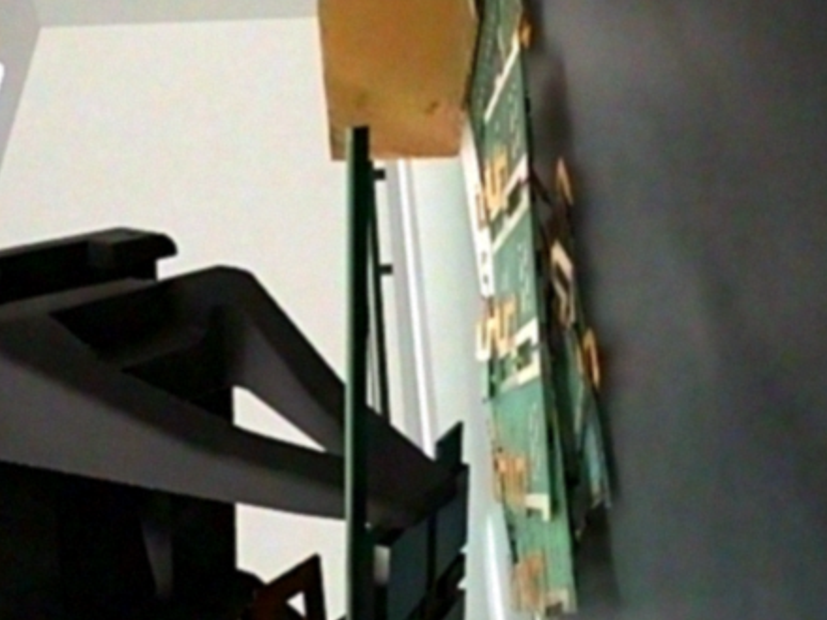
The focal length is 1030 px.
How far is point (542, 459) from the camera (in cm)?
32.5
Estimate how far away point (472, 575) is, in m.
0.77
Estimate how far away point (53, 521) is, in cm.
19.3
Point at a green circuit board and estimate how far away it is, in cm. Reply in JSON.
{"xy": [515, 143], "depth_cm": 35.9}
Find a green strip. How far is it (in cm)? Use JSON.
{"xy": [354, 194], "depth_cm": 13.5}
